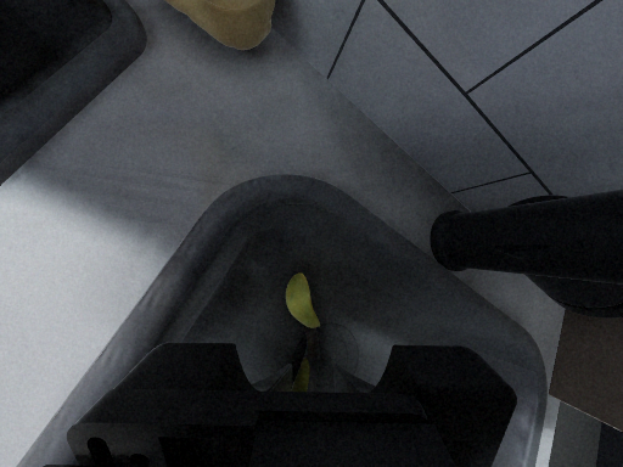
(1) Less than 3 inches from the camera: is that where the yellow green spoon located at (x=303, y=377) is? Yes or no?
Solution: no
(2) Less than 0.9 inches from the camera: is that where pixel (x=225, y=369) is? Yes or no?
Solution: no
(3) Less than 2.4 inches from the camera: is that where pixel (x=325, y=240) is? Yes or no?
Solution: no
(4) Less than 3.1 inches from the camera: is that where pixel (x=383, y=352) is? Yes or no?
Solution: no
(5) Less than 1.4 inches from the camera: is that where pixel (x=83, y=262) is? Yes or no?
Solution: no
(6) Less than 1 inch from the camera: is that where pixel (x=568, y=108) is? Yes or no?
Solution: no
